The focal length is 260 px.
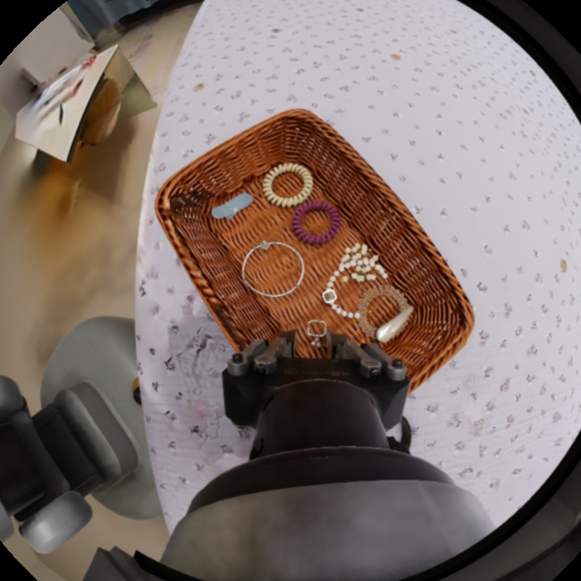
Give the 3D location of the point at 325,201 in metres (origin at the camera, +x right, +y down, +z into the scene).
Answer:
(0.038, -0.097, 0.272)

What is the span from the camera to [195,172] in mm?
229

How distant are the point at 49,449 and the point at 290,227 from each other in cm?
65.1

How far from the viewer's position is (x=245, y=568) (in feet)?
0.056

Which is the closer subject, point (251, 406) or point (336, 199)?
point (251, 406)

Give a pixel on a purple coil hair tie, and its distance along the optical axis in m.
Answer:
(337,218), 0.258 m

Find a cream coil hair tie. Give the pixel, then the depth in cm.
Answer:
(291, 166), 27.4 cm

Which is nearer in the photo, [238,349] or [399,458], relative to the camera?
[399,458]

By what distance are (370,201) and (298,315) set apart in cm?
13.2

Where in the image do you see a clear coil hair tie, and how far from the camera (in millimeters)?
[363,323], 249 millimeters

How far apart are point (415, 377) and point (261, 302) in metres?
0.160

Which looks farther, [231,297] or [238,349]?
[231,297]

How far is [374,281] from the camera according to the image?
258 millimetres

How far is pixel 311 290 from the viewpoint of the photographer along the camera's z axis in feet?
0.850

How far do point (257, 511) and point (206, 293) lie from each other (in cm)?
19.3

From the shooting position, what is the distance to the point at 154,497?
42.5 centimetres

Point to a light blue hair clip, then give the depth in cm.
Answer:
[229,206], 26.2 cm

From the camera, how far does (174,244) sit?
21.5cm

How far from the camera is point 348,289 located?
0.846ft

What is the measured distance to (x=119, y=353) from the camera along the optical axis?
474 mm

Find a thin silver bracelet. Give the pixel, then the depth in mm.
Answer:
[267, 245], 261 mm

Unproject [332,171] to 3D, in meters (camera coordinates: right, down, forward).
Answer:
(0.043, -0.126, 0.254)
